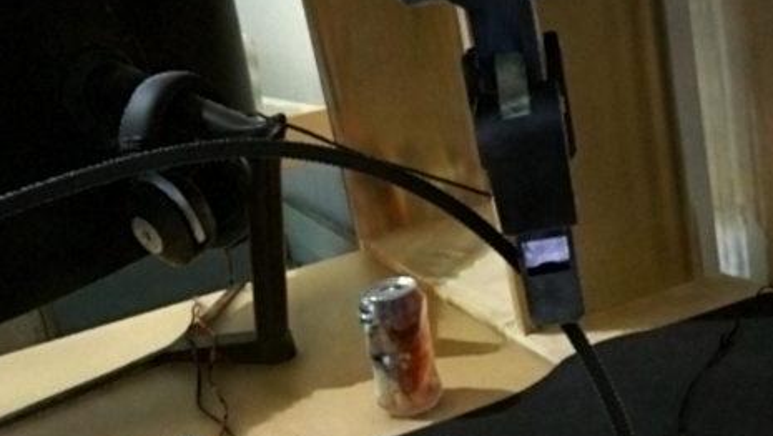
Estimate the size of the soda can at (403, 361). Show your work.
Real span ≈ 13.0 cm
Edge pixels: (386, 279), (414, 414)
Span in the image = √((414 − 386)² + (414 − 279)²) = 138 px
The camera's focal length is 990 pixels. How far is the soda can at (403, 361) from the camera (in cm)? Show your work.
Distance = focal length × real span ÷ span in the image = 990 × 13.0 ÷ 138 = 93.3 cm
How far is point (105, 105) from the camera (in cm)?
114.8
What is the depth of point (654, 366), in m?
0.860
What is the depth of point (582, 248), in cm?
102.0
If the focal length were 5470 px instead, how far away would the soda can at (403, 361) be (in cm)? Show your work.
Distance = focal length × real span ÷ span in the image = 5470 × 13.0 ÷ 138 = 515.3 cm
